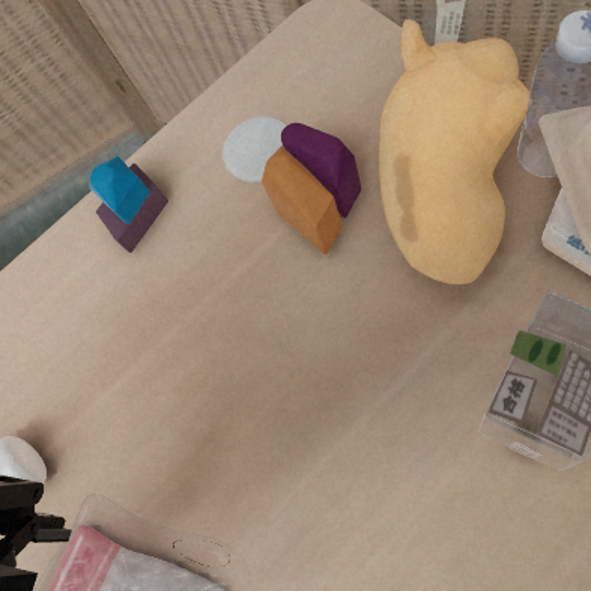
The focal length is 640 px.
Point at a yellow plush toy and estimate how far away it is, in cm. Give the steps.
Pixel: (438, 136)
Opposite edges: (380, 125), (505, 150)
Span in the image = √((505 − 380)² + (150 − 125)²) = 127 px
Actual span ≈ 10.6 cm
Depth = focal length × actual span ÷ span in the image = 640 × 10.6 ÷ 127 = 53.4 cm
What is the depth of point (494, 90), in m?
0.537
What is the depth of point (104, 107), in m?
1.419
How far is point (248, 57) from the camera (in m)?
0.671
